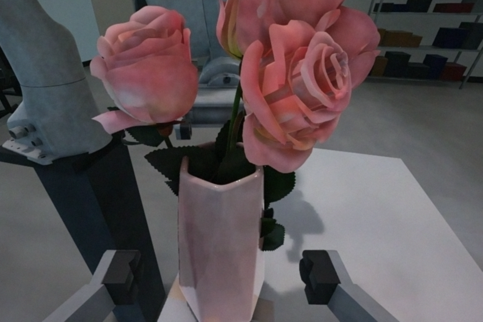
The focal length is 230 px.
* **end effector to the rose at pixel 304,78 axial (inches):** 1.0
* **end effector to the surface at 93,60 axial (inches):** 2.5
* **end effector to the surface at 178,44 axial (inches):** 3.0
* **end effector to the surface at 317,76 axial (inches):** 1.4
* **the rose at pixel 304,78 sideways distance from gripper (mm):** right by 33
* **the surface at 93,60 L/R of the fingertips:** left
